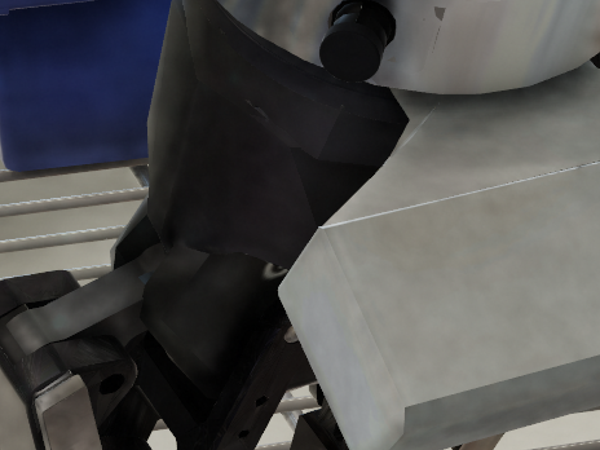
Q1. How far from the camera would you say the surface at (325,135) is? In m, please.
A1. Around 0.768 metres.

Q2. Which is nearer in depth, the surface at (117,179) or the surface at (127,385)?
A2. The surface at (127,385).

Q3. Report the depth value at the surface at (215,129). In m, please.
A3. Around 0.785 metres.

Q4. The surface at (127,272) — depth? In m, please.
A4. Around 0.815 metres.

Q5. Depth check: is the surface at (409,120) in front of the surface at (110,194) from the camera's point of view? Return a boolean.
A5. True

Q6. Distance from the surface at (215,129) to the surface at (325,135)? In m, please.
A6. Around 0.026 metres.

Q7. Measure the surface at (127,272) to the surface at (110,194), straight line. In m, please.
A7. Around 0.370 metres.

